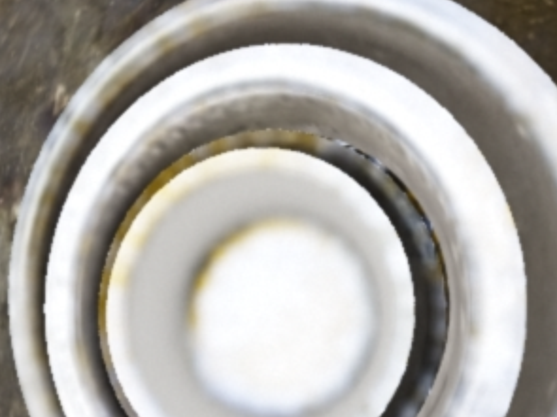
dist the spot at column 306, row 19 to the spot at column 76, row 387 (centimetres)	16.0
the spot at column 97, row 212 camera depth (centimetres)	18.5
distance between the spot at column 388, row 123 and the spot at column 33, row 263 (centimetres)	15.1
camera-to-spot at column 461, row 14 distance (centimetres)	13.1
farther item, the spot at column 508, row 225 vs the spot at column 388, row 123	spot at column 388, row 123
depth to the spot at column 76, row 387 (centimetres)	17.0
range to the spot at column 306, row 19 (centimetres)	16.1
